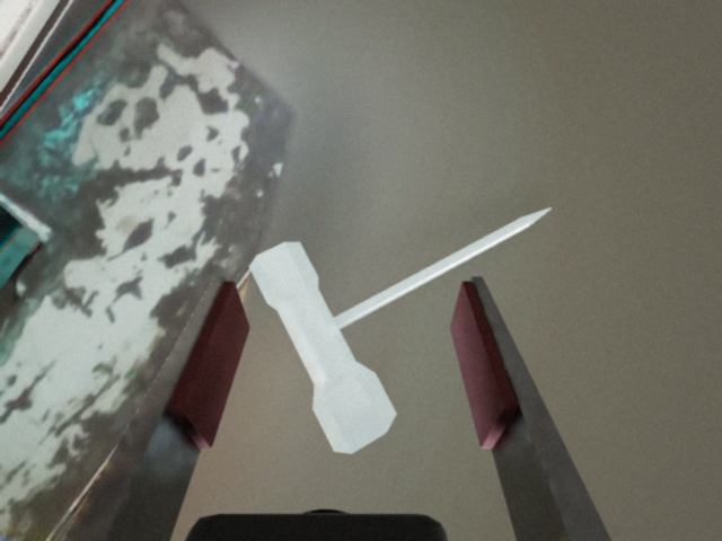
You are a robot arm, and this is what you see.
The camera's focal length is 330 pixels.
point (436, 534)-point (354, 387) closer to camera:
point (436, 534)
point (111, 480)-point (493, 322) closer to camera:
point (111, 480)
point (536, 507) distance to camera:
2.6 in
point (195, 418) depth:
3.2 in
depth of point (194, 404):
3.1 in
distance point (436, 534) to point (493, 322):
2.7 in
